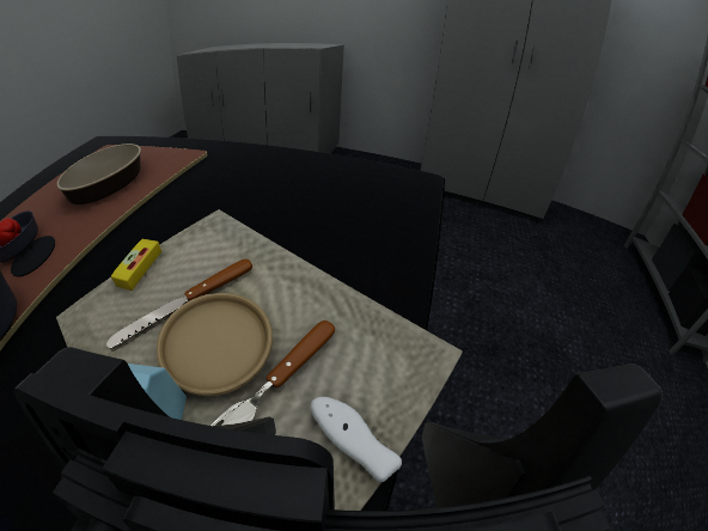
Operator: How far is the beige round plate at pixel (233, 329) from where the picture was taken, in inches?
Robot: ~12.6 inches
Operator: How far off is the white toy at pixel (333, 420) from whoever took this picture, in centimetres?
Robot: ~24.8 centimetres
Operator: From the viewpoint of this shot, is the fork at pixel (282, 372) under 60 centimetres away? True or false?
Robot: true
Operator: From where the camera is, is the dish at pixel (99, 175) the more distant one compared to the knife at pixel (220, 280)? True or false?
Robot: true
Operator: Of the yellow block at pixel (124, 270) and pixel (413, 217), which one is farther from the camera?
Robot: pixel (413, 217)
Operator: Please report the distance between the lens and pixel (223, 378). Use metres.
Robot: ~0.276 metres
